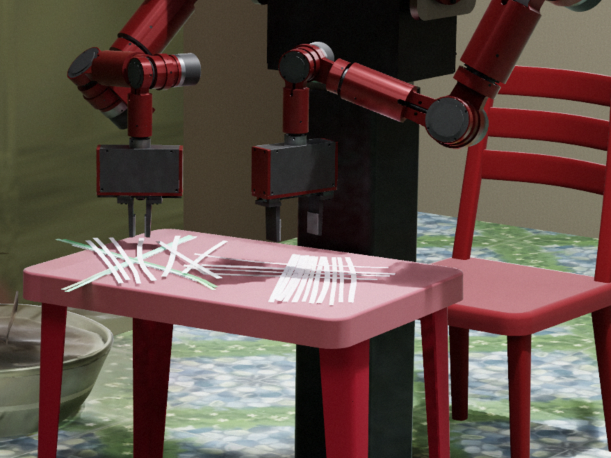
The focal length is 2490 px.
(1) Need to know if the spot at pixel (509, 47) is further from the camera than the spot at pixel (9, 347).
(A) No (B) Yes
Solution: A
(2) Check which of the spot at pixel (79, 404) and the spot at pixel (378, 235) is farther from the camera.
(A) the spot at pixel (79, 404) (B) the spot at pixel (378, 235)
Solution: A
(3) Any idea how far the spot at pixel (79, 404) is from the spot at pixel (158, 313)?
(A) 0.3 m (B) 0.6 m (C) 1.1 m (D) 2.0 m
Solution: C
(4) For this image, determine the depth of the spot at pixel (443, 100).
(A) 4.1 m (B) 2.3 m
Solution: A
